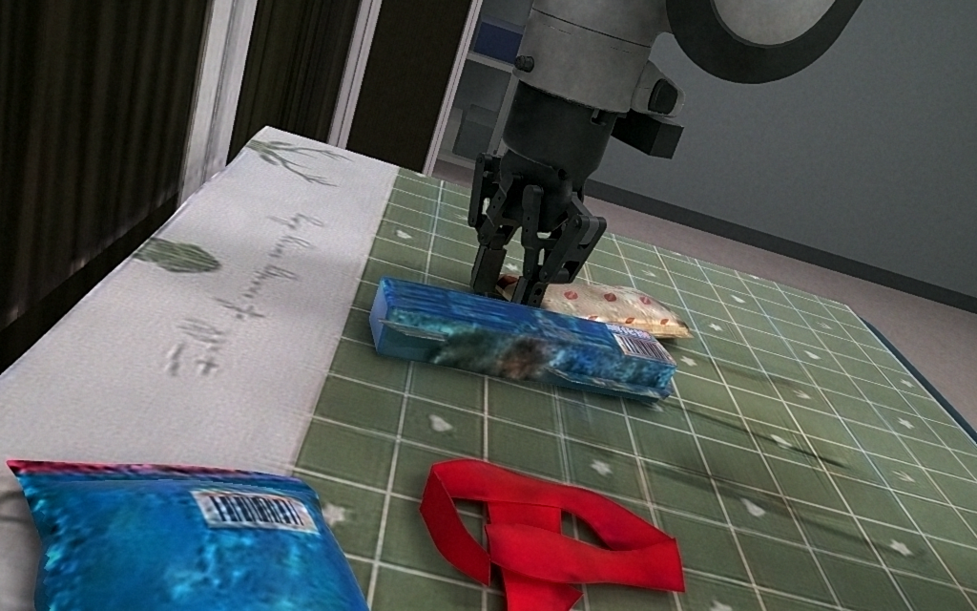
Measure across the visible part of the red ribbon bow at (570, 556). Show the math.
True size ≈ 13.4 cm
Opposite edges: (421, 516), (685, 587)
Apparent size = √((685 - 421)² + (587 - 516)²) = 273 px
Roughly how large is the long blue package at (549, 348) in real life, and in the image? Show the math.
True size ≈ 21.3 cm
Opposite edges: (370, 313), (673, 373)
Apparent size = √((673 - 370)² + (373 - 313)²) = 309 px
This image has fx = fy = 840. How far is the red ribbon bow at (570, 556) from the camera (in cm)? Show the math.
Distance = focal length × true size / apparent size = 840 × 13.4 / 273 = 41.2 cm
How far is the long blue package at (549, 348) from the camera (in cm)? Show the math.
Distance = focal length × true size / apparent size = 840 × 21.3 / 309 = 57.9 cm
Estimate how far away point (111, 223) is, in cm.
90.9
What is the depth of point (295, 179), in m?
0.793
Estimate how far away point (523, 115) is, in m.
0.584
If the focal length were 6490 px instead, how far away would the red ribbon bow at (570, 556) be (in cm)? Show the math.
Distance = focal length × true size / apparent size = 6490 × 13.4 / 273 = 318.6 cm
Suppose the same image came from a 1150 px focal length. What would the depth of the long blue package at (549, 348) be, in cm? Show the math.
Distance = focal length × true size / apparent size = 1150 × 21.3 / 309 = 79.3 cm
